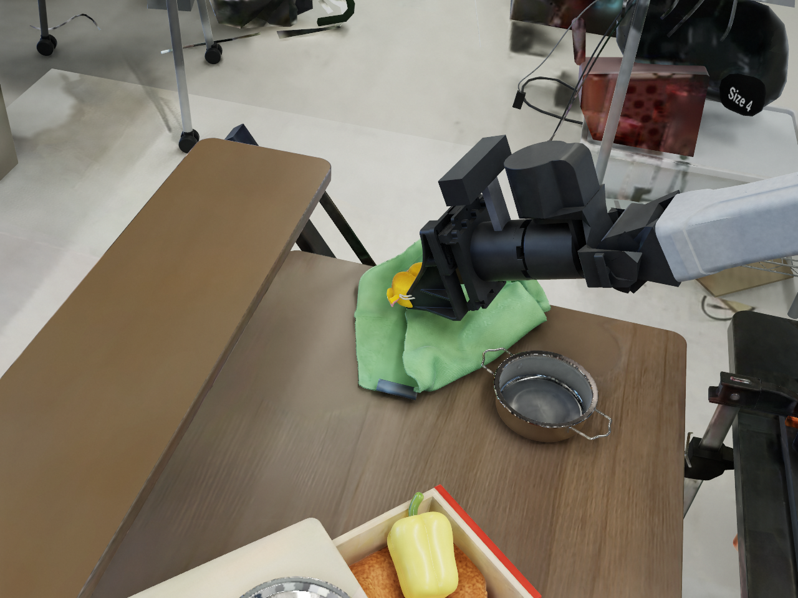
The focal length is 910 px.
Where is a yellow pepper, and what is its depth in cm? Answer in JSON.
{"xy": [411, 536], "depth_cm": 63.7}
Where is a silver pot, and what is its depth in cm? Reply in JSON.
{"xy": [538, 392], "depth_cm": 89.2}
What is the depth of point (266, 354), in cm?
90.9
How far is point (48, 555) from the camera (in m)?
0.579
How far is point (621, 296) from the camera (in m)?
2.140
